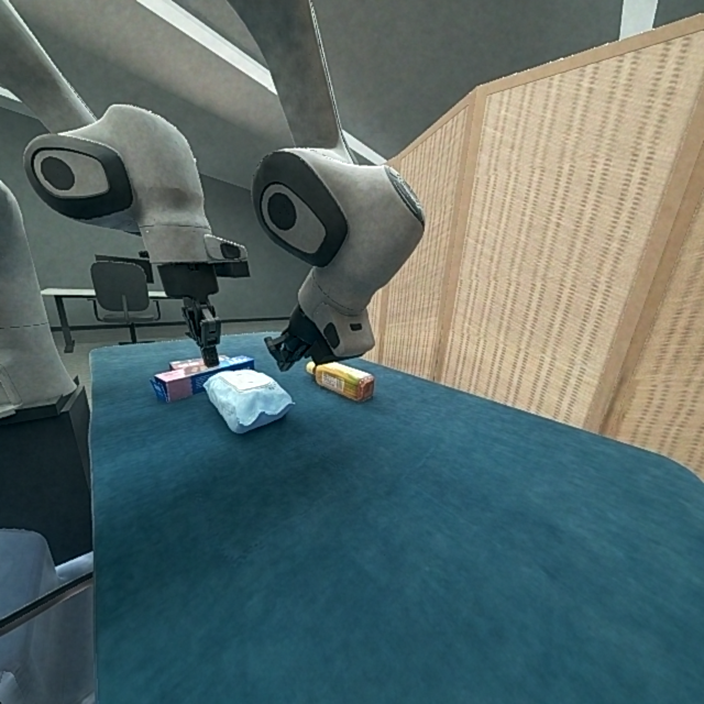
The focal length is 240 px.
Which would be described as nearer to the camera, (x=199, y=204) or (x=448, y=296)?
(x=199, y=204)

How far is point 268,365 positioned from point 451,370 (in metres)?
0.755

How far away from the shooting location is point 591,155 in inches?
28.79

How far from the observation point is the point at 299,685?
0.161 m

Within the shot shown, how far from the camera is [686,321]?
679 mm

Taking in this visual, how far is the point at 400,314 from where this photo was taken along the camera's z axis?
1335mm

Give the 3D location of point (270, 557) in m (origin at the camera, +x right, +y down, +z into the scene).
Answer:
(-0.079, 0.199, 0.235)

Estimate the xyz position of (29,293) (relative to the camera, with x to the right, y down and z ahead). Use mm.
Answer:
(-569, -104, 428)

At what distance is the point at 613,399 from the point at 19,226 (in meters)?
1.500

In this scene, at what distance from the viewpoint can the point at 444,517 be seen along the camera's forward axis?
0.289m

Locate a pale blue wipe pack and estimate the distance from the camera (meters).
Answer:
(245, 415), 0.410 meters

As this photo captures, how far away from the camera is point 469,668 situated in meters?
0.173

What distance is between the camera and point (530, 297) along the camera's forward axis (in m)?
0.869

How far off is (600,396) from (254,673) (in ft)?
3.666

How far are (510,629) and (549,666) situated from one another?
0.025 m

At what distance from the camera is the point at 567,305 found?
821mm

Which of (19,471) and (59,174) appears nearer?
(59,174)

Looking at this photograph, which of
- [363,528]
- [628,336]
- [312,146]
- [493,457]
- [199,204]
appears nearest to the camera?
[363,528]
